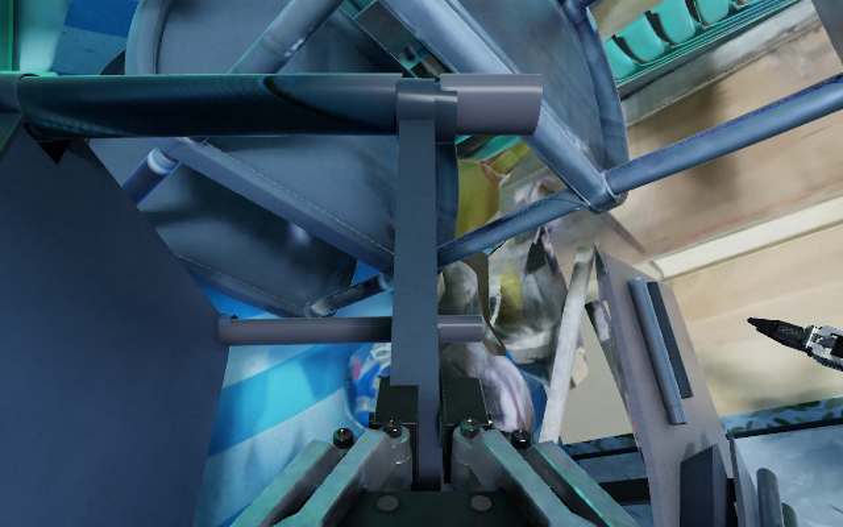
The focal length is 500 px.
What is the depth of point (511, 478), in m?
0.107
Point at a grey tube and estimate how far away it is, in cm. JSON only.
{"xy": [646, 328], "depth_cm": 68.5}
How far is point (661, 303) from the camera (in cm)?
74.4
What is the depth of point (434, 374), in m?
0.161
